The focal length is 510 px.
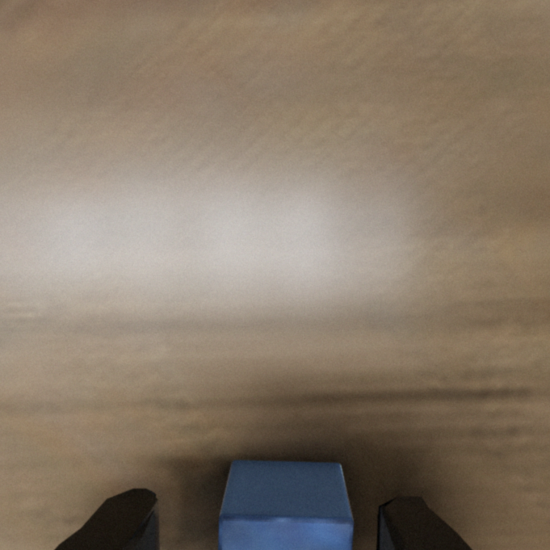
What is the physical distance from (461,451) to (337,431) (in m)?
0.033

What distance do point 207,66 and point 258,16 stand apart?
0.017m

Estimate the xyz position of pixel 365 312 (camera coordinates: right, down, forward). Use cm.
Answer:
(2.3, 1.0, 13.2)

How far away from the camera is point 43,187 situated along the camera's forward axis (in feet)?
0.428

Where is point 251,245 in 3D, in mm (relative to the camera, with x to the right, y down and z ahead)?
(-6, -8, 131)

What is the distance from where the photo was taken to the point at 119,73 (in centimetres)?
12.7

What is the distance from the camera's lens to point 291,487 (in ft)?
0.402

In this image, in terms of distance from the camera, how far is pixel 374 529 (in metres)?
0.138

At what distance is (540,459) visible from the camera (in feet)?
0.444

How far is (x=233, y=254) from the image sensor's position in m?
0.131

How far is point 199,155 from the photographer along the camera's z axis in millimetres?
129

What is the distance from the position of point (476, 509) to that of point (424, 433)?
26 mm

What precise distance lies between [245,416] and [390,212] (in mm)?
65

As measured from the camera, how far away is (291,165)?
0.422 ft

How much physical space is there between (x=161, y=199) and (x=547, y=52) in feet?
0.334

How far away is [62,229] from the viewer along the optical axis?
13.2 cm

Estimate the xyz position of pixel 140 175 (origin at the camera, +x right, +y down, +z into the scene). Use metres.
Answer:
(-0.034, -0.025, 0.130)
